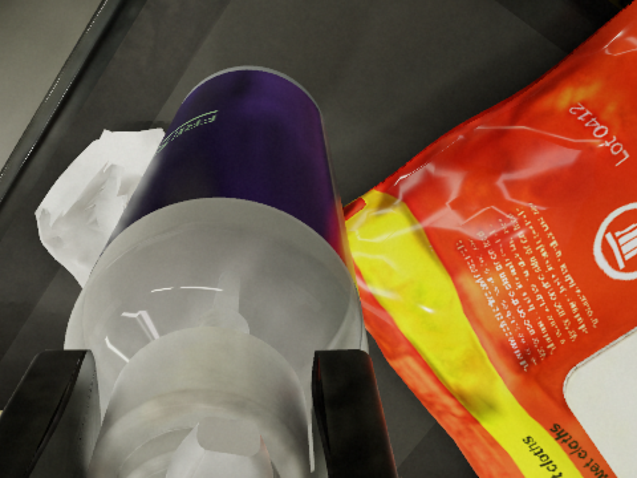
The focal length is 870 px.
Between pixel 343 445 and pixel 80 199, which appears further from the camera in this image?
pixel 80 199

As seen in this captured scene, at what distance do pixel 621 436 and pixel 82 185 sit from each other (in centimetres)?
20.9

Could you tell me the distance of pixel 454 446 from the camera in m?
0.360

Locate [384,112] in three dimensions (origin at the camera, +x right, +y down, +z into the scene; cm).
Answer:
(2.4, -4.6, 31.6)

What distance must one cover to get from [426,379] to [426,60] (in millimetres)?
112

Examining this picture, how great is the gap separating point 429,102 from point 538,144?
0.166 ft

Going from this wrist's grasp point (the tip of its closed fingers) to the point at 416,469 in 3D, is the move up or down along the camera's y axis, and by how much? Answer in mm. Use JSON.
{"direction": "down", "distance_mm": 73}

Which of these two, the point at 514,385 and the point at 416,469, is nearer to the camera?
the point at 514,385

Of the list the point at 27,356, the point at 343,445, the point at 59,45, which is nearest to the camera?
the point at 343,445

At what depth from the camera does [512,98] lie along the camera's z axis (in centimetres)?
28.9

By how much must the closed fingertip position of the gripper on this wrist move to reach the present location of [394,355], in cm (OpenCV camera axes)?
(4.1, 1.7, 18.4)

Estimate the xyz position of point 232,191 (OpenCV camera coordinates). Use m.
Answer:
(-0.014, -0.008, 0.139)

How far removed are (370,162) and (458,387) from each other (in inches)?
3.40

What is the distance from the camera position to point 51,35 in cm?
109.6

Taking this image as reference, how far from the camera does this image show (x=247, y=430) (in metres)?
0.062

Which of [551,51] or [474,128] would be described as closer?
[474,128]

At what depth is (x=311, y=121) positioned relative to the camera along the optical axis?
0.219m

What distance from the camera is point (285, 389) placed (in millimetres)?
110

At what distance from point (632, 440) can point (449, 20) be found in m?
0.159

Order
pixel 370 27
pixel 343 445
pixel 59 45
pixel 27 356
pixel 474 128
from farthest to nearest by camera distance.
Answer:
1. pixel 59 45
2. pixel 27 356
3. pixel 370 27
4. pixel 474 128
5. pixel 343 445

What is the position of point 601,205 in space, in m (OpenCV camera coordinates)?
(0.089, -0.011, 0.279)

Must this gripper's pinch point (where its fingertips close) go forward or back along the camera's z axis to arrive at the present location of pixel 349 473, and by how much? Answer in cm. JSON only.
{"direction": "back", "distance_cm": 3.0}

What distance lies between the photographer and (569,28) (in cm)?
30.9

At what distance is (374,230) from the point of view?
28.9 cm

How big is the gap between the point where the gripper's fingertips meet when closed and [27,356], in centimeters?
24.8

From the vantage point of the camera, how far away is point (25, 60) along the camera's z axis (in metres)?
1.105

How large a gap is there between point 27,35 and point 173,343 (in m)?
1.080
